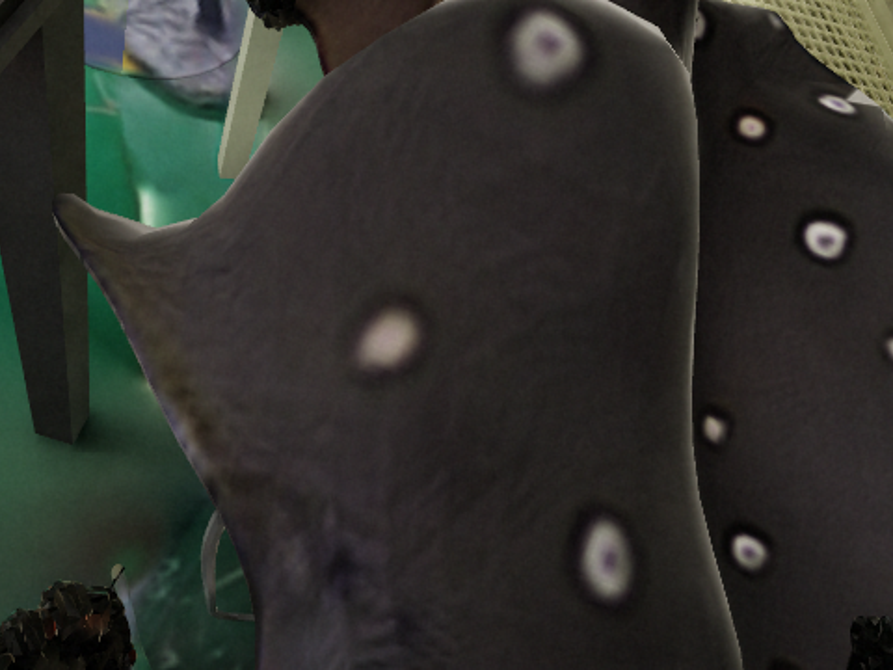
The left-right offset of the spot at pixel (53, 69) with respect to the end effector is 23.8 cm left.
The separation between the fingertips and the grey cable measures 33.5 cm.
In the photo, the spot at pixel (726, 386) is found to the right of the gripper.
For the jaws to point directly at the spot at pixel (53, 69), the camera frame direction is up.
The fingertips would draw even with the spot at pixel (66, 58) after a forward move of 37.6 cm.
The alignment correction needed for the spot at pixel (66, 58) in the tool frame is 23.7 cm left and 6.5 cm up.
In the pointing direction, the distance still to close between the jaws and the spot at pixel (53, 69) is 36.3 cm.
